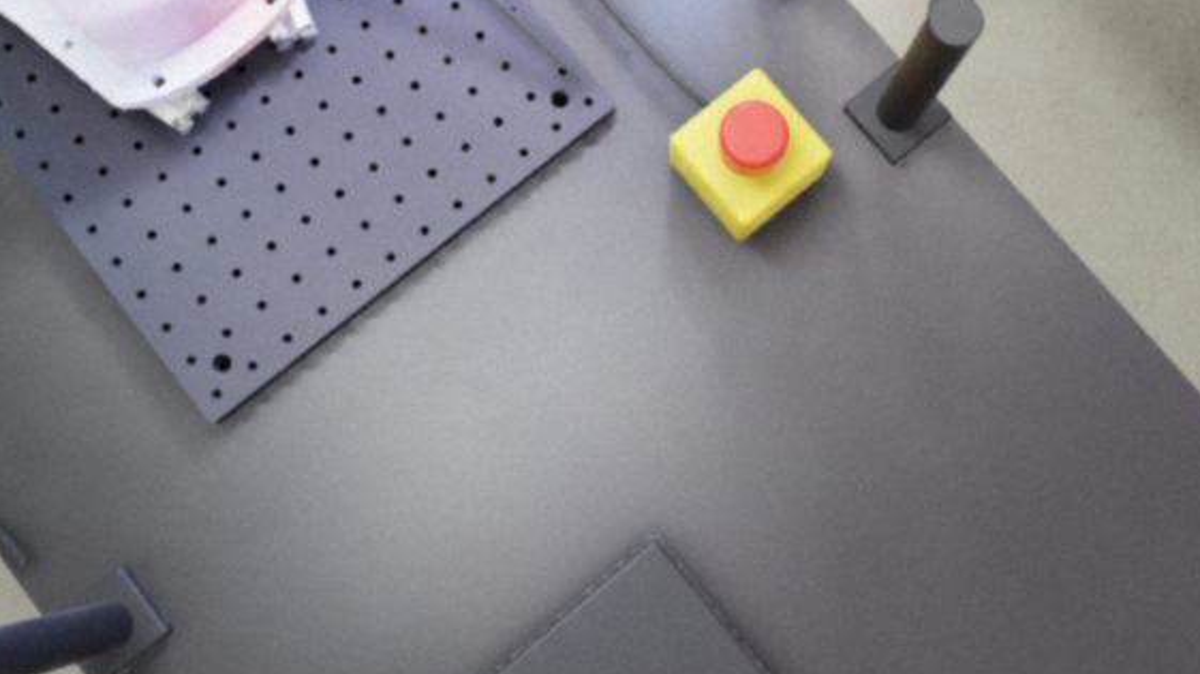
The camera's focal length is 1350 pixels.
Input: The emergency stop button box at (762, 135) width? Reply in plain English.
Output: I'd say 78 millimeters.
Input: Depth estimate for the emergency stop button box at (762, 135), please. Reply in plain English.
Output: It's 759 millimeters away.
